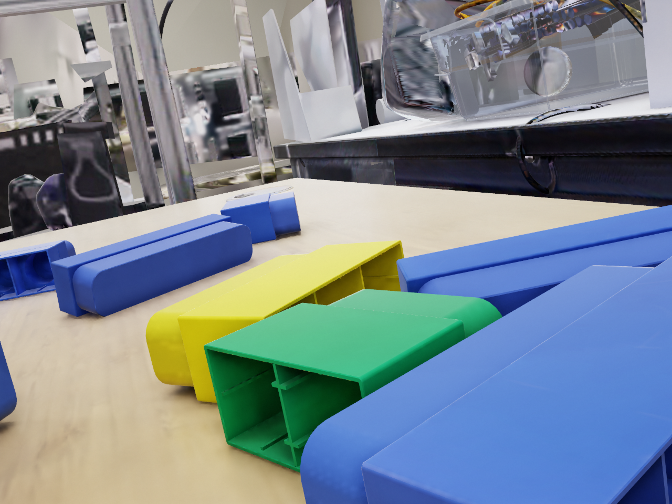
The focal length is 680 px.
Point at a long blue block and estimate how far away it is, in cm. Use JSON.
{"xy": [130, 272], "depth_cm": 39.8}
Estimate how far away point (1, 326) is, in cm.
41.5
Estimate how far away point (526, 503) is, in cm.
9.2
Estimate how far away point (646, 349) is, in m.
0.133
